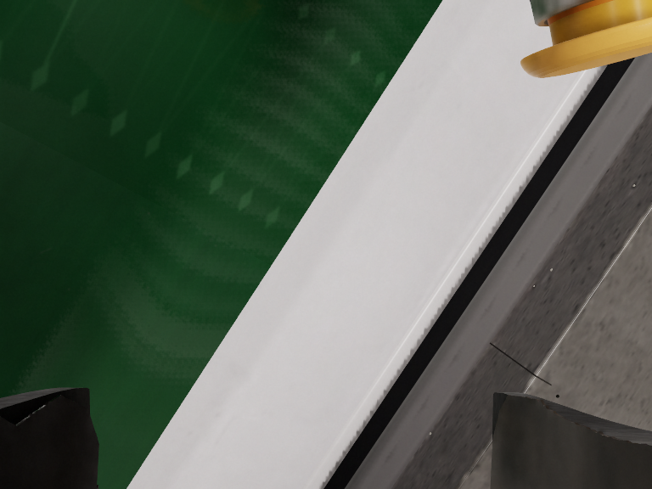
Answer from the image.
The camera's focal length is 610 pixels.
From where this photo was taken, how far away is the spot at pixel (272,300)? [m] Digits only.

0.357

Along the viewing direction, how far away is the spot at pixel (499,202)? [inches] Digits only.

16.2

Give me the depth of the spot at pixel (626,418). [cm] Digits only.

40.8

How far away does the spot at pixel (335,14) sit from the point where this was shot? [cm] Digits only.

23.9

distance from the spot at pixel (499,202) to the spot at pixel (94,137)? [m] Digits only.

0.280

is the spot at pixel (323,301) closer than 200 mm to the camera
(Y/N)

N

